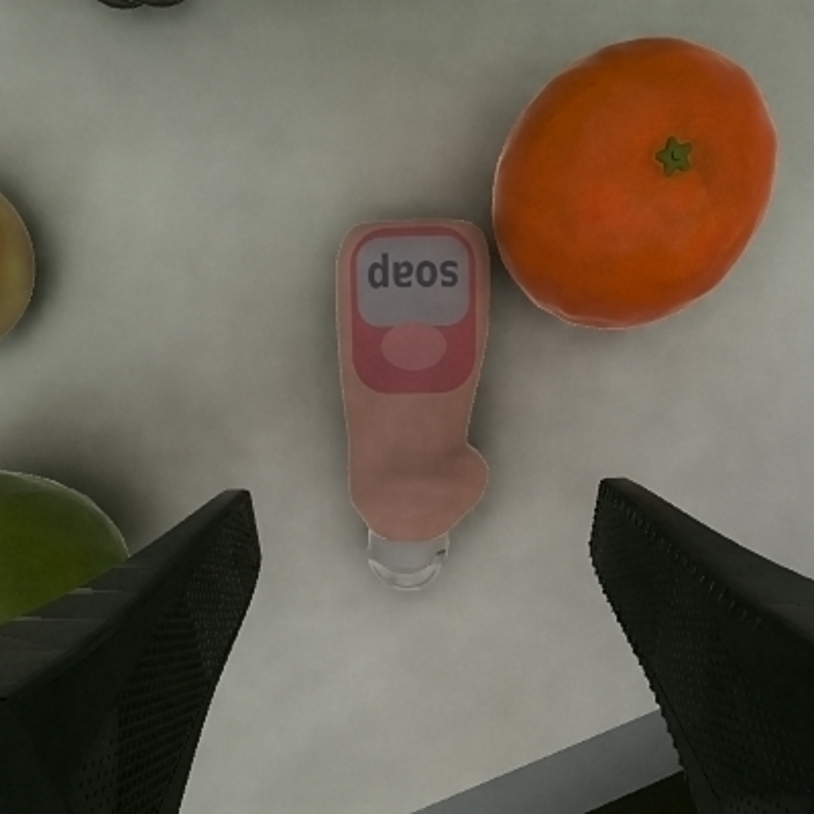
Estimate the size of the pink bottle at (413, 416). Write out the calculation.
Real size ≈ 9.7 cm
Edge pixels: (413, 219), (413, 540)
Size in pixels = 540 − 219 = 321 px
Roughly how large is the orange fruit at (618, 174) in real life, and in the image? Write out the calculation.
Real size ≈ 6.6 cm
Edge pixels: (514, 123), (750, 240)
Size in pixels = √((750 − 514)² + (240 − 123)²) = 263 px
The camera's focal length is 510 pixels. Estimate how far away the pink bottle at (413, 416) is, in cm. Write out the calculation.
Depth = focal length × real size / size in pixels = 510 × 9.7 / 321 = 15.4 cm
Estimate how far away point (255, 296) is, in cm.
18.6
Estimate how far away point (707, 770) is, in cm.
7.7
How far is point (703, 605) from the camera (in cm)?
7.7
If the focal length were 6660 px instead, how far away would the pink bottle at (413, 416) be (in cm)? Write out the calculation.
Depth = focal length × real size / size in pixels = 6660 × 9.7 / 321 = 201.3 cm
